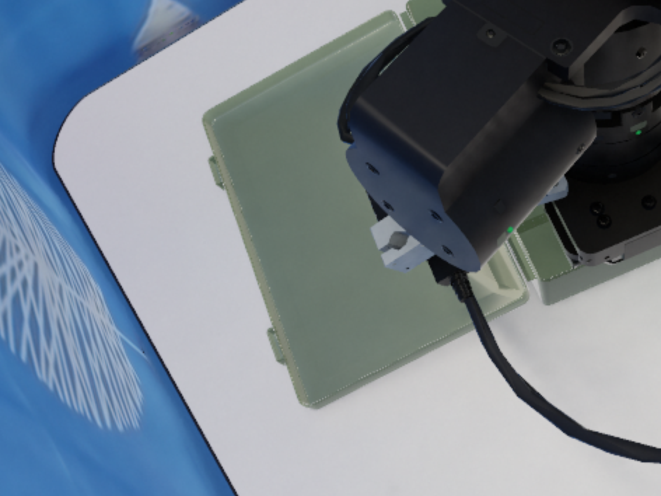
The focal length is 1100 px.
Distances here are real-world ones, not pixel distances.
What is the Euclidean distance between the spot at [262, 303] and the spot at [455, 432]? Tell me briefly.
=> They're about 13.3 centimeters apart.
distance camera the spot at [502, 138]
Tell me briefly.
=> I'd say 31.7 centimeters.
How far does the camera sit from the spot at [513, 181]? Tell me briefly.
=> 32.5 centimeters from the camera.
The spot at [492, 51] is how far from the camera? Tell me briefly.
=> About 31.1 centimeters from the camera.
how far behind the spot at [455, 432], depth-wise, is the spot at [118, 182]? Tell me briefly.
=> 10.9 centimeters more distance.
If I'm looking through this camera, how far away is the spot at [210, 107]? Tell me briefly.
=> The spot at [210, 107] sits about 68.5 centimeters away.
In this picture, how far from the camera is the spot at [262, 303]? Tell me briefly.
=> It's about 62.3 centimeters away.
